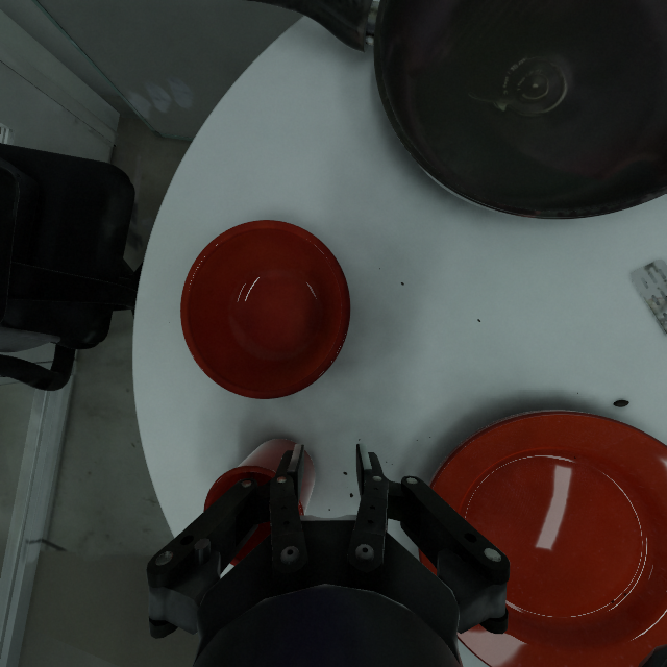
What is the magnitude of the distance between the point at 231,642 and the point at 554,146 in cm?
41.3

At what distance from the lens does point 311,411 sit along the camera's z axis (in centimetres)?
31.2

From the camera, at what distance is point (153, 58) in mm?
795

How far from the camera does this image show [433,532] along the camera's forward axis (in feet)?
0.408

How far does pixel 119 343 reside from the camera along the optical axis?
1.171m

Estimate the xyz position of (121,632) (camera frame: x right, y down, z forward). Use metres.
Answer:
(-0.907, 1.277, 1.176)

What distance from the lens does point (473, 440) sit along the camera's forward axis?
25.7cm

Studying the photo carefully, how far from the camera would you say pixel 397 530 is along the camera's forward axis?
300mm

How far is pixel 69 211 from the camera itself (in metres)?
0.630

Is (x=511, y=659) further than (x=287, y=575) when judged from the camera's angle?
Yes

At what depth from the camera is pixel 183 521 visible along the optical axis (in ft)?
1.093

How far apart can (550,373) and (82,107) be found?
64.14 inches

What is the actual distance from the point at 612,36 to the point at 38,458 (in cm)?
195.4

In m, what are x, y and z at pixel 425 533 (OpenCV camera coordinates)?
(0.043, 0.094, 0.129)

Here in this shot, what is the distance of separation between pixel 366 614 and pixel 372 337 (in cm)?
25.1

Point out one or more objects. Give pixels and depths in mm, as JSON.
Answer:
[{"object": "red bowl", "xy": [247, 331], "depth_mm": 315}, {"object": "silver slotted turner", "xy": [656, 265], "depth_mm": 265}]

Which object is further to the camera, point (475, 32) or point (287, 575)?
point (475, 32)
